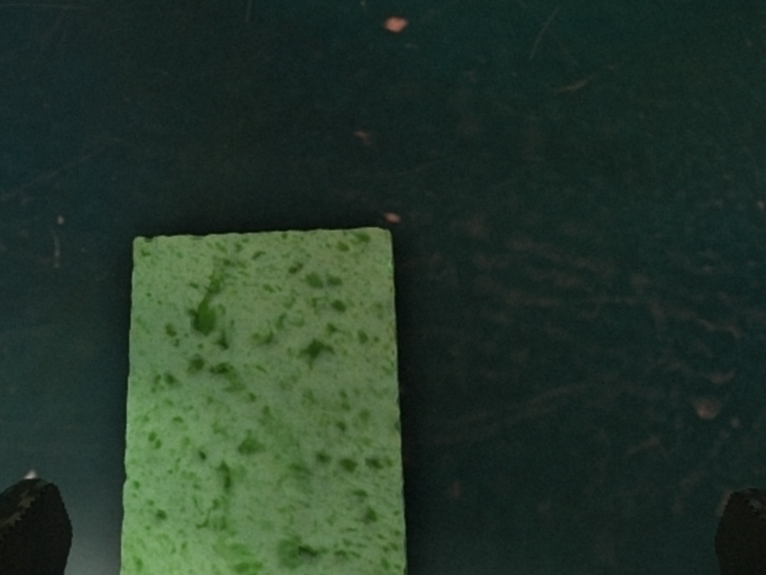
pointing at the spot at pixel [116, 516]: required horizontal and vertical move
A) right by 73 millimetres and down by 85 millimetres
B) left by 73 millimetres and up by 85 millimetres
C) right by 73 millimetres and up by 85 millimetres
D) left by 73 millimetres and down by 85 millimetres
D)
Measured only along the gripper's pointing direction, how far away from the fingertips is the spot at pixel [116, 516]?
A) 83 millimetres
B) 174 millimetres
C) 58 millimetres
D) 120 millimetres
C)
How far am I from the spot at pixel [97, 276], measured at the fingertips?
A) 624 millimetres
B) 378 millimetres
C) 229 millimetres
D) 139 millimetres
D)
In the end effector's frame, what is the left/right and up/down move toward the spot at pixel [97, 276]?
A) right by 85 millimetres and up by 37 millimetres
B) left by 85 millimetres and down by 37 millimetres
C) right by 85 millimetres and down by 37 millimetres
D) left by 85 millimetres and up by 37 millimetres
B)
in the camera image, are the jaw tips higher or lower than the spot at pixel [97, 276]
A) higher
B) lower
B)
